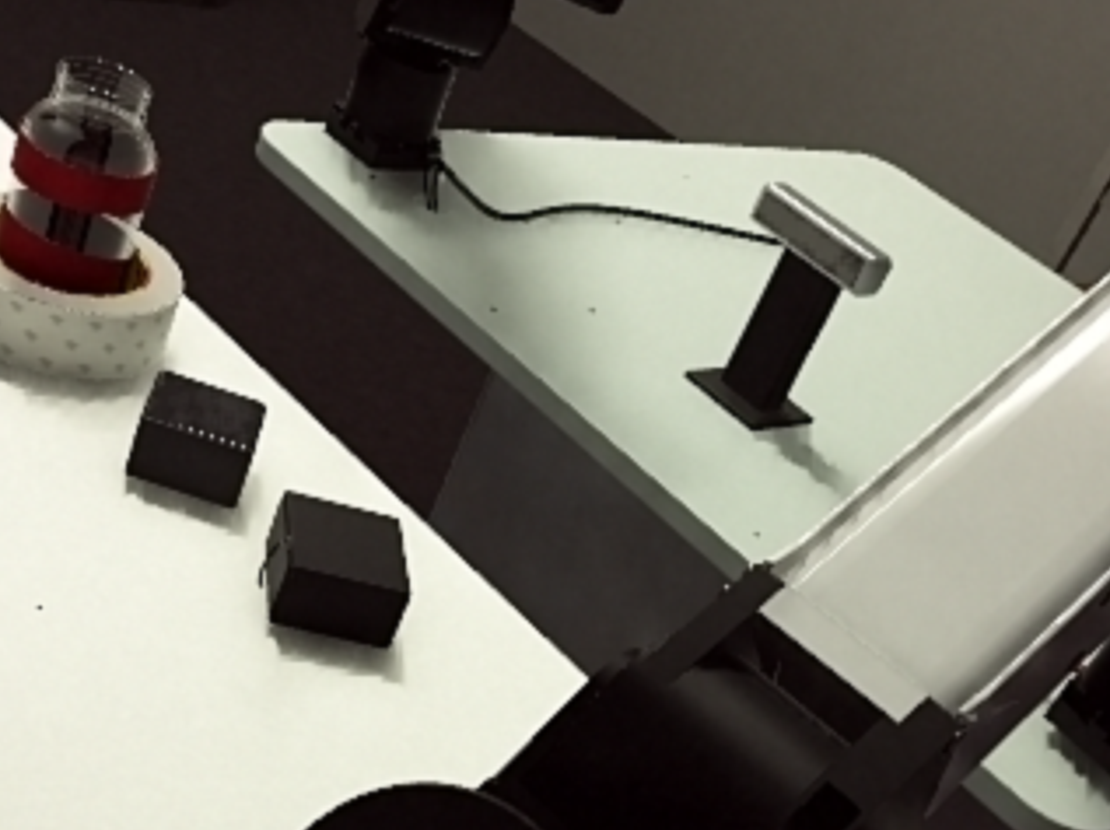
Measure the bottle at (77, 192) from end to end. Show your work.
Physical size ≈ 10.5 cm
Edge pixels: (56, 290), (107, 59)
Size in pixels = √((107 - 56)² + (290 - 59)²) = 237 px
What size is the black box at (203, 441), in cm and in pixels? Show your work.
Physical size ≈ 4.9 cm
Edge pixels: (140, 420), (251, 457)
Size in pixels = √((251 - 140)² + (457 - 420)²) = 117 px
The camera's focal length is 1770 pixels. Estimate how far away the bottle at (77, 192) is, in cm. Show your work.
Distance = focal length · physical size / size in pixels = 1770 · 10.5 / 237 = 78.4 cm
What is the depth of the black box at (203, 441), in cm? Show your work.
Distance = focal length · physical size / size in pixels = 1770 · 4.9 / 117 = 74.1 cm
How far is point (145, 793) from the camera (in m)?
0.61
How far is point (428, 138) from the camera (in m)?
1.14
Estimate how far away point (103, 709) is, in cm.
63.4
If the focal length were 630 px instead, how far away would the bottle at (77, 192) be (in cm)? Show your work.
Distance = focal length · physical size / size in pixels = 630 · 10.5 / 237 = 27.9 cm
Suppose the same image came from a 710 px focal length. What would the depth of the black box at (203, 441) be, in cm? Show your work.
Distance = focal length · physical size / size in pixels = 710 · 4.9 / 117 = 29.7 cm
